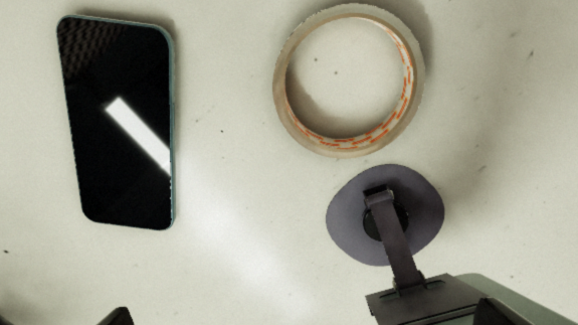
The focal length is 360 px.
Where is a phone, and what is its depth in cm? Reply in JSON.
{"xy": [112, 89], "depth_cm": 23.4}
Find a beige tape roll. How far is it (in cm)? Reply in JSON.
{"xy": [381, 19], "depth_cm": 19.9}
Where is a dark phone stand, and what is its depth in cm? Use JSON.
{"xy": [386, 223], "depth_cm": 24.7}
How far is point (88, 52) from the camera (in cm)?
22.5
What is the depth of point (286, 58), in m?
0.210
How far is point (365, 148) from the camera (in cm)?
23.0
